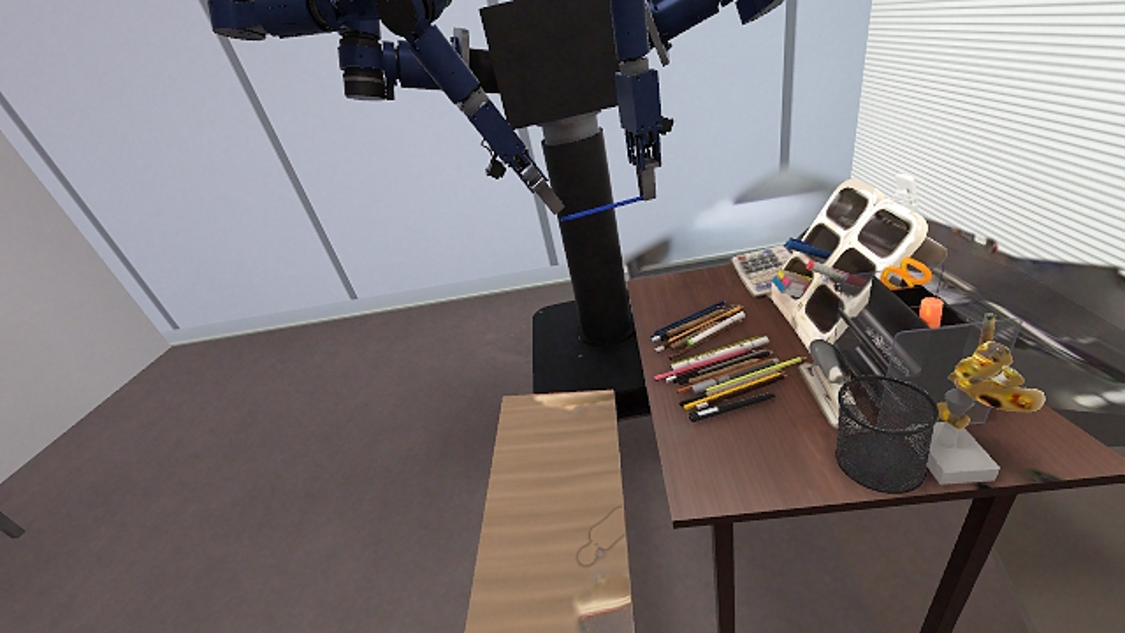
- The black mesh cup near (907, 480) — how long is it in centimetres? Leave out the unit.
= 12.6
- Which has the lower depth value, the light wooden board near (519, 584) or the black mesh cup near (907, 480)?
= black mesh cup
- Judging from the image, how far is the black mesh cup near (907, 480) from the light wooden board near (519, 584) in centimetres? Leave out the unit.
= 59.4
